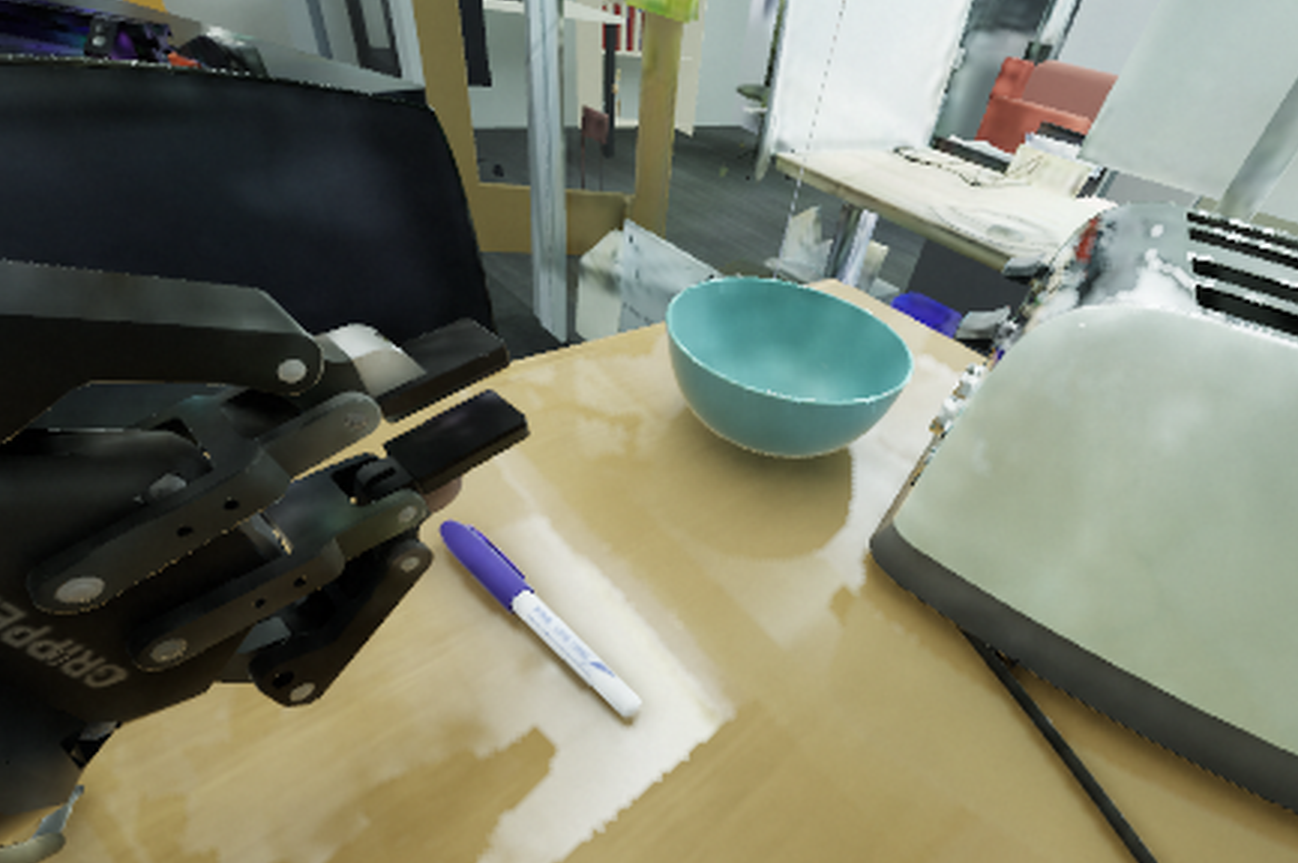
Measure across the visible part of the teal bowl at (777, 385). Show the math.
Actual size ≈ 14.5 cm
Edges: (669, 341), (897, 398)
Size in pixels = √((897 − 669)² + (398 − 341)²) = 235 px
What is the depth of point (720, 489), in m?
0.365
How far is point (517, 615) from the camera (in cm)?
27.6
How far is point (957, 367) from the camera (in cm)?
54.6
